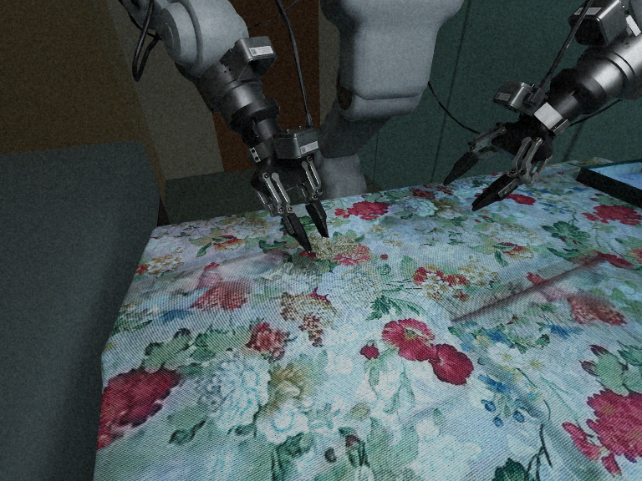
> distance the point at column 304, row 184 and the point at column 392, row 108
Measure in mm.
483 millimetres
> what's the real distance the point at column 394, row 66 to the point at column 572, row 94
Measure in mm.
418 millimetres
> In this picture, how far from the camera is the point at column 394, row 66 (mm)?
692 millimetres
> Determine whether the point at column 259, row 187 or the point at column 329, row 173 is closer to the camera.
the point at column 259, row 187
